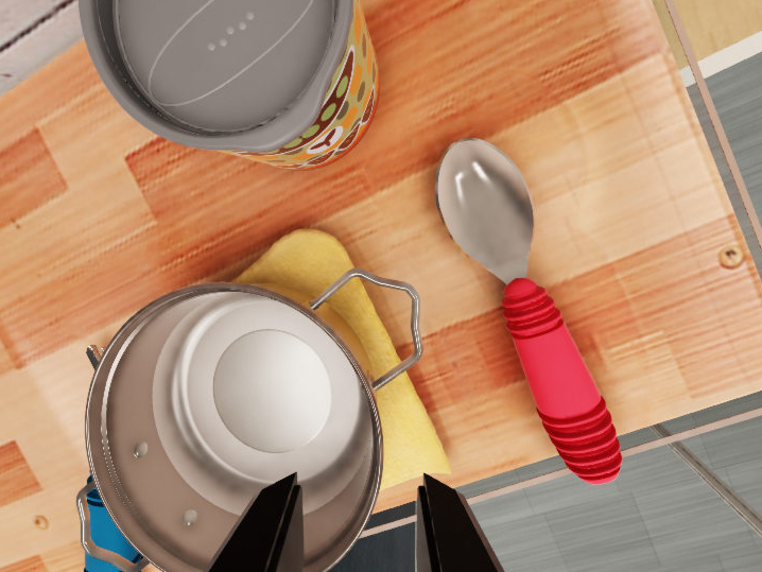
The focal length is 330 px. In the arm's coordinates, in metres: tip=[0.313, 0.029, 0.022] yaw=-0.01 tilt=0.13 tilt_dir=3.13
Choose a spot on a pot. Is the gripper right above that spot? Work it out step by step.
Pot: pixel (205, 436)
Where the gripper would land: (372, 452)
Gap right in the picture ≈ -0.077 m
Gap up in the picture ≈ -0.021 m, ignoring height (the point only appears above the landing spot because of the viewpoint)
Picture right, in the arm's axes = (cos(yaw), sin(yaw)) = (cos(-0.01), sin(-0.01)) = (1.000, -0.010)
Picture up, in the arm's axes = (-sin(yaw), cos(yaw)) = (0.010, 1.000)
Move = gap right · picture right + gap up · picture up = -0.077 · (1.000, -0.010) + (-0.021) · (0.010, 1.000) = (-0.077, -0.020) m
Target = tip + move = (0.313, 0.029) + (-0.077, -0.020) = (0.236, 0.009) m
Distance to move = √((-0.077)² + (-0.020)²) = 0.080 m
Lined up (within 0.02 m)? 0.080 ≥ 0.02, so no
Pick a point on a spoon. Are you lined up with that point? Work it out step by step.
Spoon: pixel (480, 228)
Where the gripper would land: (372, 452)
Gap right in the picture ≈ 0.037 m
Gap up in the picture ≈ 0.069 m
Picture right, in the arm's axes = (cos(yaw), sin(yaw)) = (cos(-0.01), sin(-0.01)) = (1.000, -0.010)
Picture up, in the arm's axes = (-sin(yaw), cos(yaw)) = (0.010, 1.000)
Move = gap right · picture right + gap up · picture up = 0.037 · (1.000, -0.010) + 0.069 · (0.010, 1.000) = (0.038, 0.069) m
Target = tip + move = (0.313, 0.029) + (0.038, 0.069) = (0.351, 0.098) m
Distance to move = √(0.038² + 0.069²) = 0.079 m
Lined up (within 0.02 m)? 0.079 ≥ 0.02, so no
